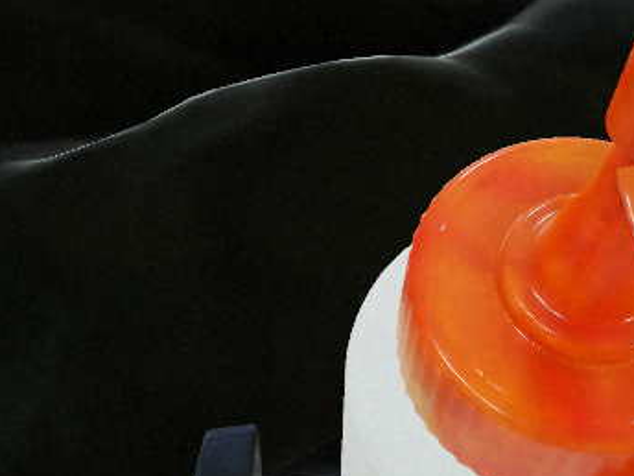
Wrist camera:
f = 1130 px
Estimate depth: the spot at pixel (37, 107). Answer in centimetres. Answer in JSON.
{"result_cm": 31.0}
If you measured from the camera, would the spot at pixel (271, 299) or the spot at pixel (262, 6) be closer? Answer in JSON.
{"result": "spot at pixel (271, 299)"}
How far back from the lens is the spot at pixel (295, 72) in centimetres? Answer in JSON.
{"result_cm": 28.0}
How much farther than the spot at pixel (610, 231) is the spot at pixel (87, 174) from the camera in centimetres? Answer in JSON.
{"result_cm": 16.8}
